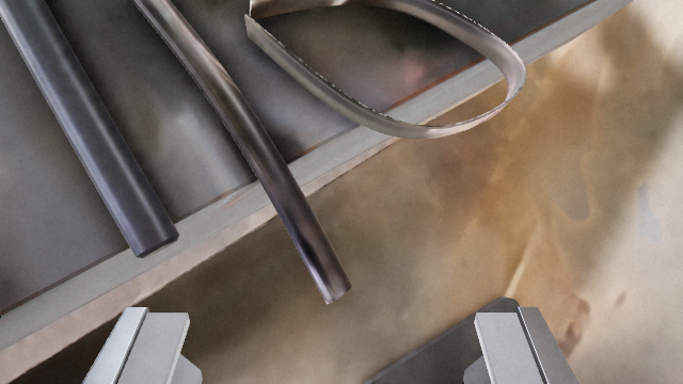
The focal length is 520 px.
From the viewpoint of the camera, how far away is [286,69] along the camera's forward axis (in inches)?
11.11

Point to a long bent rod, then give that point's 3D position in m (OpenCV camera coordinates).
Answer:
(276, 191), at (-0.033, 0.000, 0.265)

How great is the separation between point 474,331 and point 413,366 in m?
0.164

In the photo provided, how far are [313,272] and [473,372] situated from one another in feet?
0.550

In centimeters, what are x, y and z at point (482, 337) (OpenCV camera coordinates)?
(2.5, 2.6, 9.3)

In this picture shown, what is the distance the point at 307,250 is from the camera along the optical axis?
265 mm

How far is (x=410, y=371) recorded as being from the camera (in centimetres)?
116.6

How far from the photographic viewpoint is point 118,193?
0.246m

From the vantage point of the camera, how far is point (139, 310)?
96mm

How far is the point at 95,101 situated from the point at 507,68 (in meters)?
0.219

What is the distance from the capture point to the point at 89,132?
0.806 feet

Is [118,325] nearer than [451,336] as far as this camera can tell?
Yes

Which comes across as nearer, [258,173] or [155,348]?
[155,348]

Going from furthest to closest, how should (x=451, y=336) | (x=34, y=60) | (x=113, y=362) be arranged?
(x=451, y=336) → (x=34, y=60) → (x=113, y=362)

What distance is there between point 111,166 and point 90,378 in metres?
0.181

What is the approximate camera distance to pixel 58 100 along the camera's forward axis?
0.806 ft

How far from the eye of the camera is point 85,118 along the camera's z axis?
0.808 feet

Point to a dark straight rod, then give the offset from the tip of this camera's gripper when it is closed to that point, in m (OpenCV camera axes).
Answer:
[44, 47], offset (-0.139, -0.097, 0.140)

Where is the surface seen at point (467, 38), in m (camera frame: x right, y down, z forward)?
(0.071, -0.086, 0.292)
